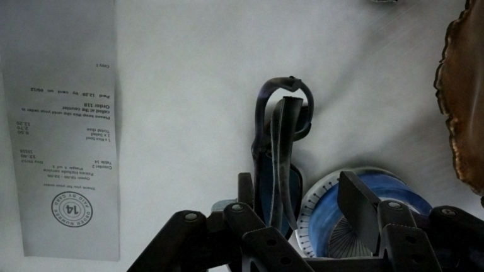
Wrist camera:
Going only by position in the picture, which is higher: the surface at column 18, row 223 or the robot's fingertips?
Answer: the robot's fingertips
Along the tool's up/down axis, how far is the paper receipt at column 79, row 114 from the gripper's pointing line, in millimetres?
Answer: up: 29
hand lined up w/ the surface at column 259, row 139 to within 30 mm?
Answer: yes
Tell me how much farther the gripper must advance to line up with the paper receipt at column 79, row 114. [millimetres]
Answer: 62
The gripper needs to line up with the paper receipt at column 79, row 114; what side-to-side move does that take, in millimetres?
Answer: left: 149
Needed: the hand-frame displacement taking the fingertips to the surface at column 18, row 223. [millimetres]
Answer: left: 214, down: 64 and forward: 65
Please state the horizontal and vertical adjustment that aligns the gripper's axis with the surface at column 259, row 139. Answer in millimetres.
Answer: left: 15 and up: 12
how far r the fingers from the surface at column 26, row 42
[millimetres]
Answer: 206
